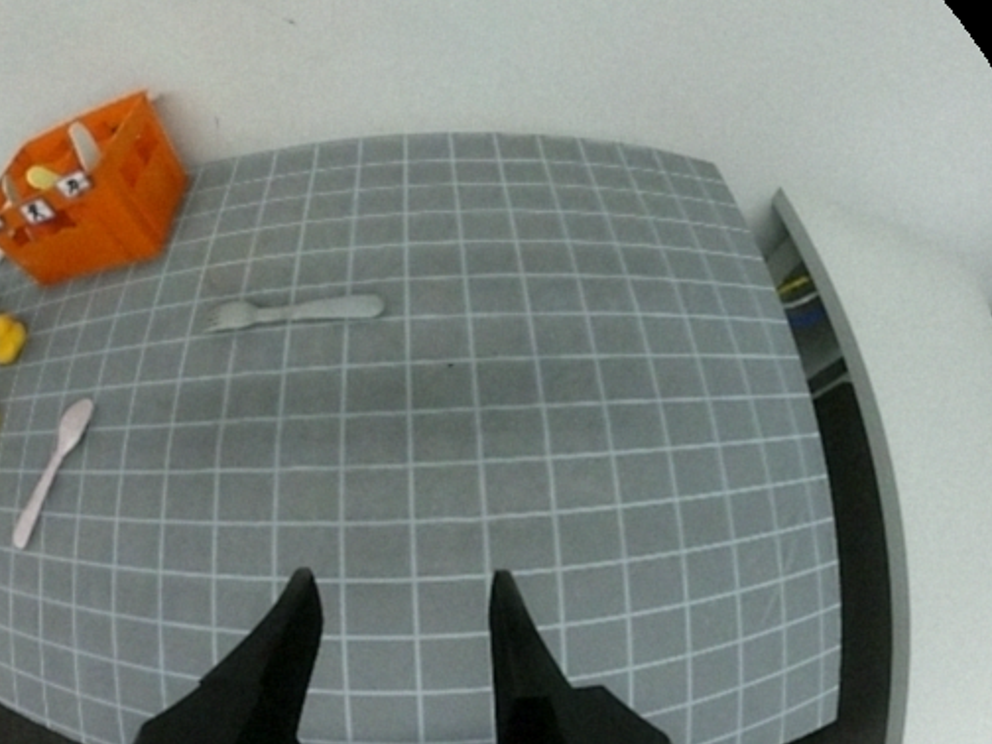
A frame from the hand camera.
Operator: Lateral offset direction of the grey green fork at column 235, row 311 relative to the TCP: left or right?
Robot: left
Operator: how far to the point at column 498, row 339 from the fingertips
Answer in cm. Leave out the unit.
Robot: 24.8
Operator: Determine if the pink spoon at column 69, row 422 is positioned left of the end effector.
Robot: yep
